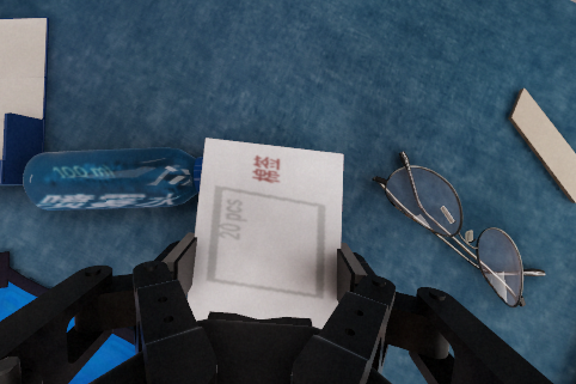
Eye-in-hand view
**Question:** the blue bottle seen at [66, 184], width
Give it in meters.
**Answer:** In reality, the blue bottle seen at [66, 184] is 0.040m wide.

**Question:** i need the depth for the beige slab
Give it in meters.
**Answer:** The beige slab sits 0.203m from the camera.

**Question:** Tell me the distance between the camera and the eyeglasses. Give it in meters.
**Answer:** From the viewpoint of this photo, the eyeglasses are 0.186m away.

